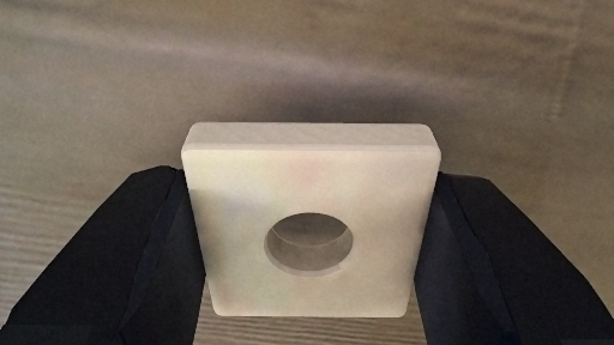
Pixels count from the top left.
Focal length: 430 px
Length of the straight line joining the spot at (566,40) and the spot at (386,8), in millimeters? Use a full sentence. The distance from the spot at (566,40) to the spot at (386,8) is 38mm.
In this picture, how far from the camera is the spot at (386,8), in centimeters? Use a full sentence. From the lens, the spot at (386,8) is about 8.4cm away.
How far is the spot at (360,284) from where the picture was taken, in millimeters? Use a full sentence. The range from the camera to the spot at (360,284) is 88mm.
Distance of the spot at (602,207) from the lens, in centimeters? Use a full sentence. The spot at (602,207) sits 11.5cm from the camera.
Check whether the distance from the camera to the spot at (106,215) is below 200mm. yep
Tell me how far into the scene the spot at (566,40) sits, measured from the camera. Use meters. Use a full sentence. The depth of the spot at (566,40) is 0.088m.
